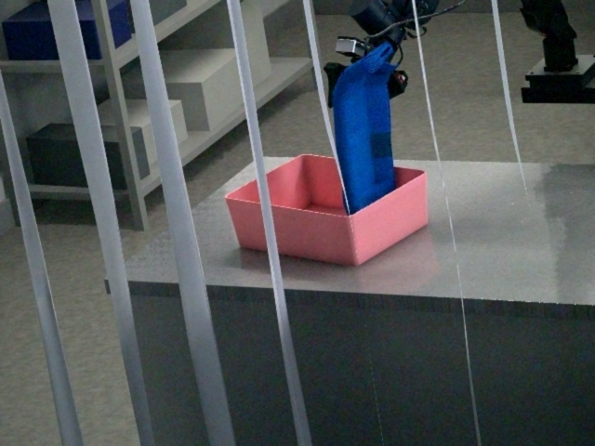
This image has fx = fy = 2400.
Say how far pixel 539,303 is from pixel 343,133. Report lengths in m.
=> 0.54 metres.
How far is pixel 274,170 from me, looking through this camera, in m?
=> 4.56 metres.
I'd like the distance from the camera to pixel 343,133. Report lengths in m.
=> 4.35 metres.
Between pixel 316,228 and pixel 274,170, what's the distance, in m?
=> 0.27 metres.
